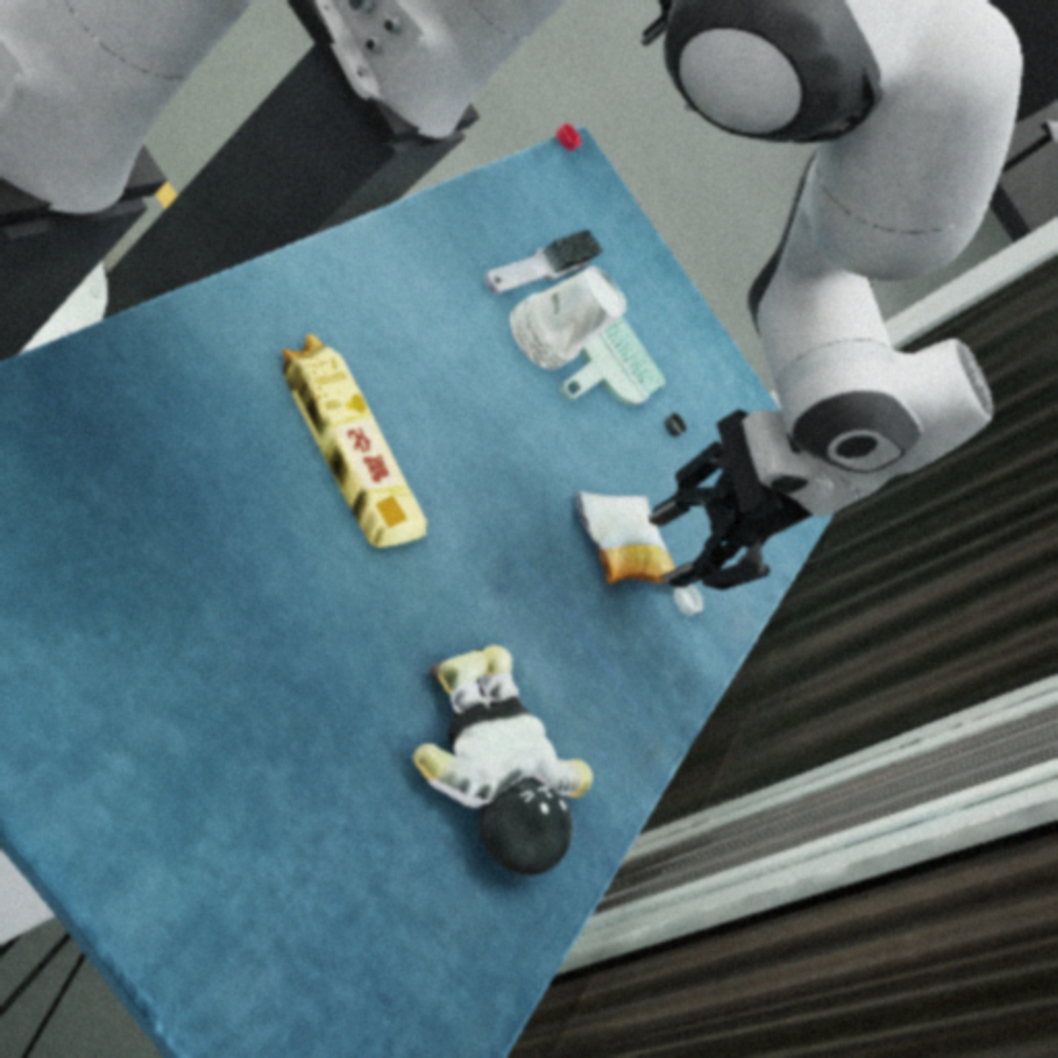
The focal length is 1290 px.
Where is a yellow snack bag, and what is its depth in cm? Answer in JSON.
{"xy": [350, 465], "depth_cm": 104.1}
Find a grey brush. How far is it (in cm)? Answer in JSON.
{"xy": [556, 265], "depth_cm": 141.9}
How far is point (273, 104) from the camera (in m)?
1.377
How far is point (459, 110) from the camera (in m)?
1.353
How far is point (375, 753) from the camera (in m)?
0.952
